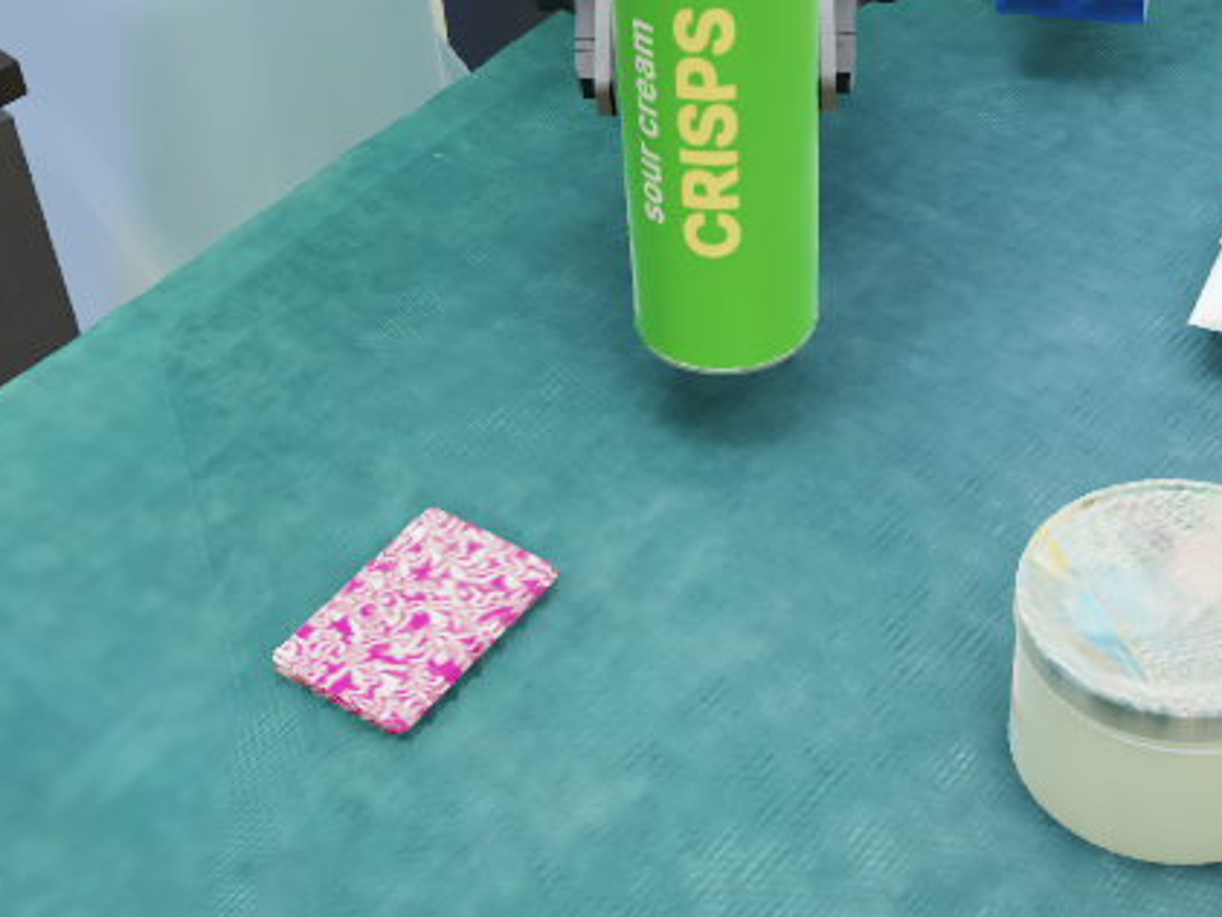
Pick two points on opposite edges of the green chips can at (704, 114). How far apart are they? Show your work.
True size ≈ 6.5 cm
Endpoints: (621, 120), (818, 106)
Size in pixels = √((818 - 621)² + (120 - 106)²) = 197 px
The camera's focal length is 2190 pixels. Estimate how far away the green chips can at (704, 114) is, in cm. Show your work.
Distance from the camera = focal length × true size / size in pixels = 2190 × 6.5 / 197 = 72.3 cm
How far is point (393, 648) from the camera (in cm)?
74.6
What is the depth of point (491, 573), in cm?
76.9
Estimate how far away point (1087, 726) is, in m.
0.647
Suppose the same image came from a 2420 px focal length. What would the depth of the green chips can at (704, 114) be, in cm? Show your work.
Distance from the camera = focal length × true size / size in pixels = 2420 × 6.5 / 197 = 79.8 cm
